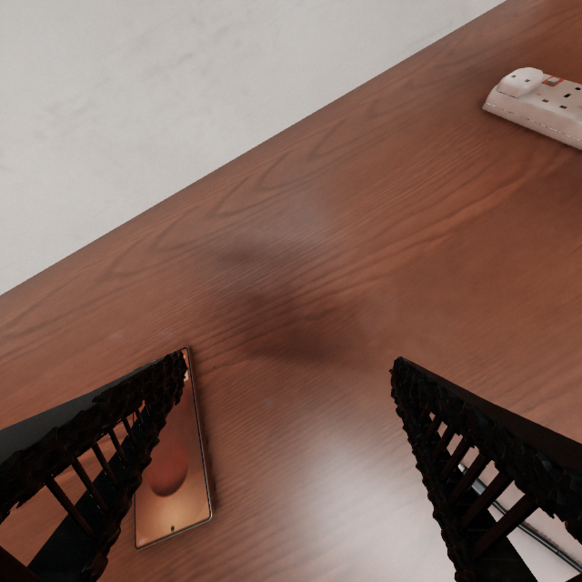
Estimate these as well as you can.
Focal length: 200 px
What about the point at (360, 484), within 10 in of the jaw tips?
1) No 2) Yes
2
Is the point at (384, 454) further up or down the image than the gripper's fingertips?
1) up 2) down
2
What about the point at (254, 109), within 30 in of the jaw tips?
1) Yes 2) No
1
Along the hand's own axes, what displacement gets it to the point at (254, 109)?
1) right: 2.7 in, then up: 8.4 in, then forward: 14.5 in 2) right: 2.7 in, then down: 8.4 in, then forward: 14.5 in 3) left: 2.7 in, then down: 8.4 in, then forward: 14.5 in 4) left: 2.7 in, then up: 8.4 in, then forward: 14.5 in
4
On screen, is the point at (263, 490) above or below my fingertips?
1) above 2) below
2
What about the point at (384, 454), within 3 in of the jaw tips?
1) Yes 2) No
2
